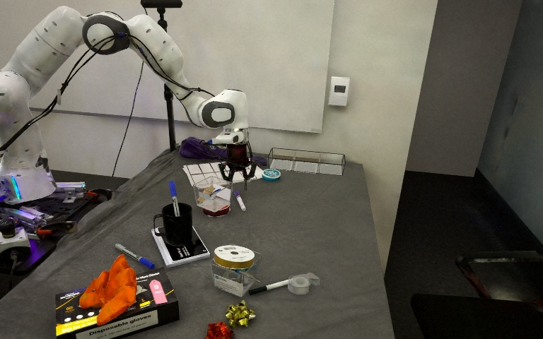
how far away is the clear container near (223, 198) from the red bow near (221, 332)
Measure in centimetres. about 53.2 centimeters
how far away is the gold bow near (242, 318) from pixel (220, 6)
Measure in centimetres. about 129.3 centimeters
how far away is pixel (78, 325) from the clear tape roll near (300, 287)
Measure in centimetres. about 49.9 centimeters
